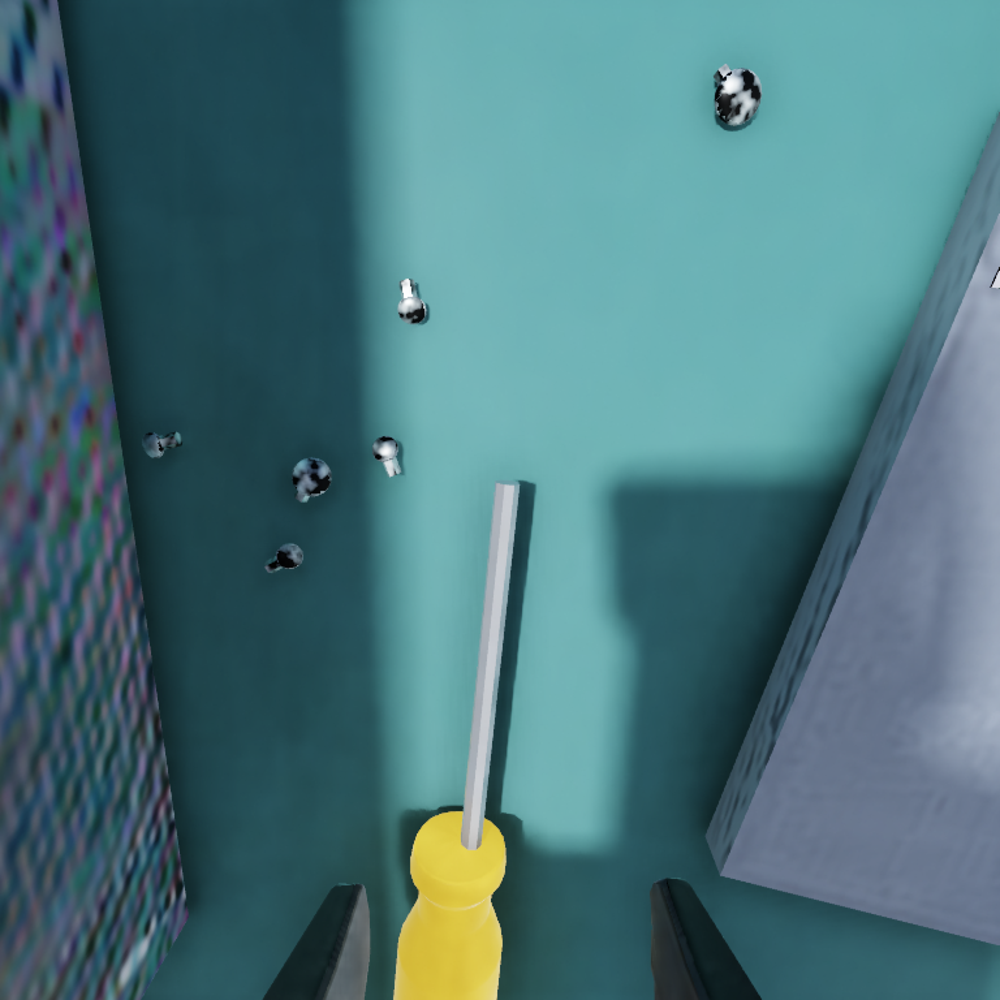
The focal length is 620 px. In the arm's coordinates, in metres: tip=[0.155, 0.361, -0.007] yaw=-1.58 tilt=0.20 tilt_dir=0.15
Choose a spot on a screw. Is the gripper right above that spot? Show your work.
Screw: at (738, 94)
Spot straight below the gripper: (511, 810)
Offset right in the image ≈ 0.030 m
Offset up in the image ≈ 0.119 m
Image right, in the arm's axes = (cos(yaw), sin(yaw)) = (cos(-1.58), sin(-1.58)) = (-0.009, -1.000)
Image up, in the arm's axes = (-sin(yaw), cos(yaw)) = (1.000, -0.009)
Move = offset right × image right + offset up × image up = 0.030 × (-0.009, -1.000) + 0.119 × (1.000, -0.009) = (0.119, -0.031) m
Target = tip + move = (0.155, 0.361) + (0.119, -0.031) = (0.274, 0.330) m
Distance to move = √(0.119² + (-0.031)²) = 0.123 m
Lined up (within 0.02 m)? 0.123 ≥ 0.02, so no
